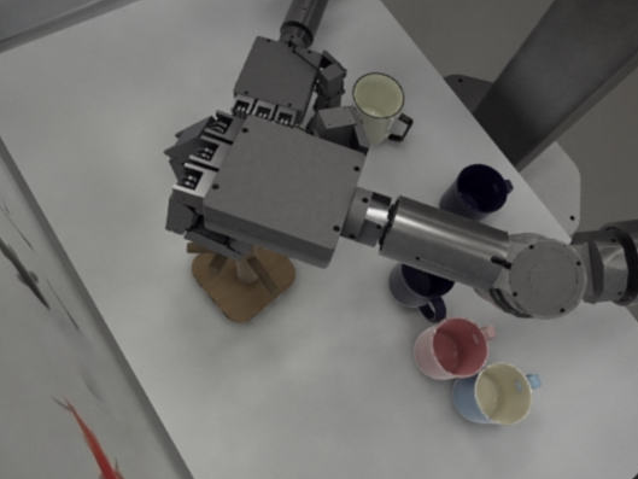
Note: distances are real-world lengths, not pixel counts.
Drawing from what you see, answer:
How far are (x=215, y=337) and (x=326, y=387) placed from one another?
0.177 meters

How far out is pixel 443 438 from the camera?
0.733 m

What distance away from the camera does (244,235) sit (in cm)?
38.5

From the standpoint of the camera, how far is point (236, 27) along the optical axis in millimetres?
913

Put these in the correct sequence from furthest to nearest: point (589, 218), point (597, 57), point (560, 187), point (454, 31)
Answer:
point (454, 31) → point (589, 218) → point (560, 187) → point (597, 57)

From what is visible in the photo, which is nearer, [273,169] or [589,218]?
[273,169]

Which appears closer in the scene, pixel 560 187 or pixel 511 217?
pixel 511 217

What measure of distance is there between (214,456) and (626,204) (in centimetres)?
168.0

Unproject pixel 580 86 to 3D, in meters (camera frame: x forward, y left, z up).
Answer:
(0.760, -0.395, 0.231)

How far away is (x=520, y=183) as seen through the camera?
0.881 metres

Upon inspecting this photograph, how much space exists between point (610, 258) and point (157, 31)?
2.631 ft

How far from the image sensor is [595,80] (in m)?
0.735

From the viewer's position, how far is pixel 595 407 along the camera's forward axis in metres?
0.774

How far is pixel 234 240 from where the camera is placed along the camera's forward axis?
16.36 inches

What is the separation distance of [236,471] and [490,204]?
1.798 ft

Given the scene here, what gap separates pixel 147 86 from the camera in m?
0.854

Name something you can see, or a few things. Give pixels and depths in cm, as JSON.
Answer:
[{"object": "cream ribbed mug", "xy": [368, 92], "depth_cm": 83.8}, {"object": "pink mug", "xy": [455, 354], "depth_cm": 76.7}, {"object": "dark blue mug", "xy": [475, 199], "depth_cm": 84.9}, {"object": "light blue mug", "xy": [493, 391], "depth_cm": 75.7}]

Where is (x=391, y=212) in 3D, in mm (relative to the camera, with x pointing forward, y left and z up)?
(386, -55, 20)
